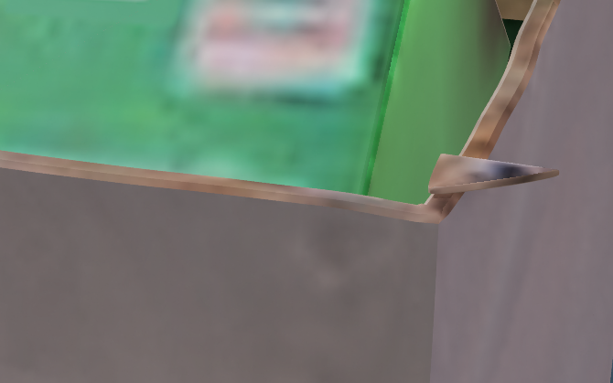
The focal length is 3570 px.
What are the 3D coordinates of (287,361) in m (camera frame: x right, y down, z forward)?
(-0.002, 0.020, 0.424)

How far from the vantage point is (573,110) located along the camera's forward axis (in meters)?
0.50

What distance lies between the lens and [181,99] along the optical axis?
474 millimetres

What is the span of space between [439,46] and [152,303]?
0.08 metres

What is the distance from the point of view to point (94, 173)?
41.7 centimetres

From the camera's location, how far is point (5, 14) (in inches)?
19.13

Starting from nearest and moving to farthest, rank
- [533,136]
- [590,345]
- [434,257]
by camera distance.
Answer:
[434,257] → [533,136] → [590,345]

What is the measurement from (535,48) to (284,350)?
0.181 feet

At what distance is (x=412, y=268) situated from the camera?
413mm

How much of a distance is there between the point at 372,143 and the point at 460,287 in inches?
1.78

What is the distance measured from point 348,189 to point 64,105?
0.04 metres

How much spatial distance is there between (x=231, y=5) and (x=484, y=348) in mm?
60

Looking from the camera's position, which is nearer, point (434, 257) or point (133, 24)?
point (434, 257)

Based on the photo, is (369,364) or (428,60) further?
(428,60)

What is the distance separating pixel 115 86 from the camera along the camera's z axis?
1.566 feet

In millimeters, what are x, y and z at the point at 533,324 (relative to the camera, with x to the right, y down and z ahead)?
(32, 19, 495)

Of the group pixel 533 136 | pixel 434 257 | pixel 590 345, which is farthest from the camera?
pixel 590 345

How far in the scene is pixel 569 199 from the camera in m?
0.51

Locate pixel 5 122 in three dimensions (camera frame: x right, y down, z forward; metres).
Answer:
(-0.040, -0.009, 0.478)

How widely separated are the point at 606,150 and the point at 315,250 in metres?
0.13

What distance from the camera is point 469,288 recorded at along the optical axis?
43.0 cm

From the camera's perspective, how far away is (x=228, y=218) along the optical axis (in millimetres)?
416

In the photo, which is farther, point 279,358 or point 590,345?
point 590,345
